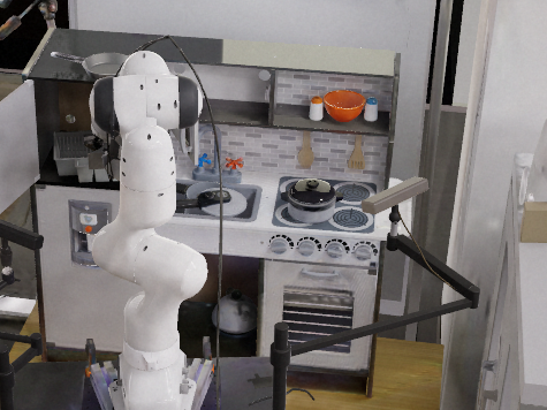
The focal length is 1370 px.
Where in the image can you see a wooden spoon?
(306, 154)

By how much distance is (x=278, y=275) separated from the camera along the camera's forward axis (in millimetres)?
3524

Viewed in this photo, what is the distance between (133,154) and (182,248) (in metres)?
0.23

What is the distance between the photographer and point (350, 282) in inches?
138.15

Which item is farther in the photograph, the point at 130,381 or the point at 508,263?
the point at 508,263

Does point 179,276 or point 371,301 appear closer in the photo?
point 179,276

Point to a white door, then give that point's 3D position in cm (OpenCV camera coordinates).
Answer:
[10,152], at (-62.6, -12.5, 327.1)

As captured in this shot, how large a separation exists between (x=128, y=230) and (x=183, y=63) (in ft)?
3.04

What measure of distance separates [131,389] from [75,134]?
0.93 m

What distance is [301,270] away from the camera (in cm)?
350.7

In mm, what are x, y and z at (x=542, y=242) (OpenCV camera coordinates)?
(597, 83, 3031)

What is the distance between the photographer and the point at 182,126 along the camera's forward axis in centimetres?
268.9

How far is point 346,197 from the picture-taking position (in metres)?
3.57

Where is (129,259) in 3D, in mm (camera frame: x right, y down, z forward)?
(-289, 110, 2748)

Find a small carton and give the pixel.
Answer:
[530, 218]

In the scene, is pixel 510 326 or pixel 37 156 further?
pixel 37 156

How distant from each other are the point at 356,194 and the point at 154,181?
1.05 metres

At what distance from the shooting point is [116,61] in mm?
3355

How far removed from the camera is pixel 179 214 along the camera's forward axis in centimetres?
346.3

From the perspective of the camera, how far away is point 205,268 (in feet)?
9.01
